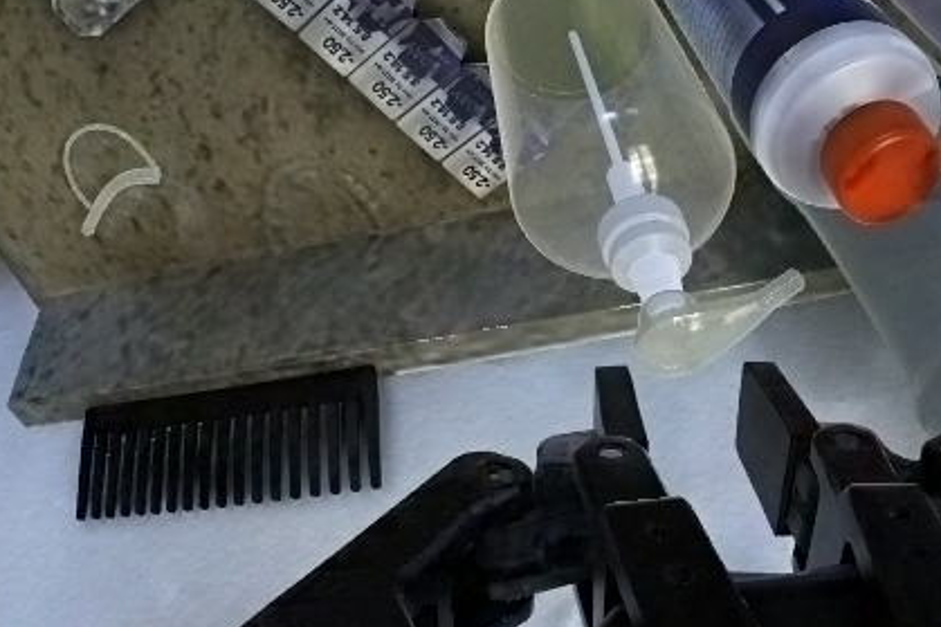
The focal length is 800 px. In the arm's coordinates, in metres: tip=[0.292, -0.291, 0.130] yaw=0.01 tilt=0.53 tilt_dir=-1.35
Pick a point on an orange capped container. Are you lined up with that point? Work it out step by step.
Orange capped container: pixel (762, 61)
Spot straight below the gripper: (613, 184)
Offset right in the image: about 0.047 m
Offset up in the image: about 0.027 m
Image right, in the arm's axes = (cos(yaw), sin(yaw)) = (cos(0.01), sin(0.01)) = (1.000, 0.010)
Image up, in the arm's axes = (-sin(yaw), cos(yaw)) = (-0.010, 1.000)
Move = offset right * image right + offset up * image up = 0.047 * (1.000, 0.010) + 0.027 * (-0.010, 1.000) = (0.047, 0.027) m
New position = tip + move = (0.292, -0.291) + (0.047, 0.027) = (0.339, -0.264) m
Distance to move = sqrt(0.047^2 + 0.027^2) = 0.054 m
Lined up (within 0.02 m)? 0.054 >= 0.02, so no
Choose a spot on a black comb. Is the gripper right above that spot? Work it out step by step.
Black comb: pixel (358, 385)
Spot straight below the gripper: (613, 184)
Offset right in the image: about -0.096 m
Offset up in the image: about -0.134 m
Image right, in the arm's axes = (cos(yaw), sin(yaw)) = (cos(0.01), sin(0.01)) = (1.000, 0.010)
Image up, in the arm's axes = (-sin(yaw), cos(yaw)) = (-0.010, 1.000)
Move = offset right * image right + offset up * image up = -0.096 * (1.000, 0.010) + (-0.134) * (-0.010, 1.000) = (-0.095, -0.135) m
New position = tip + move = (0.292, -0.291) + (-0.095, -0.135) = (0.197, -0.426) m
Distance to move = sqrt((-0.095)^2 + (-0.135)^2) = 0.165 m
Lined up (within 0.02 m)? 0.165 >= 0.02, so no
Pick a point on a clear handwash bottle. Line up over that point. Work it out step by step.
Clear handwash bottle: pixel (618, 138)
Spot straight below the gripper: (613, 184)
Offset right in the image: about 0.001 m
Offset up in the image: about 0.011 m
Image right, in the arm's axes = (cos(yaw), sin(yaw)) = (cos(0.01), sin(0.01)) = (1.000, 0.010)
Image up, in the arm's axes = (-sin(yaw), cos(yaw)) = (-0.010, 1.000)
Move = offset right * image right + offset up * image up = 0.001 * (1.000, 0.010) + 0.011 * (-0.010, 1.000) = (0.001, 0.011) m
New position = tip + move = (0.292, -0.291) + (0.001, 0.011) = (0.293, -0.280) m
Distance to move = sqrt(0.001^2 + 0.011^2) = 0.011 m
Lined up already (within 0.02 m)? 0.011 < 0.02, so yes
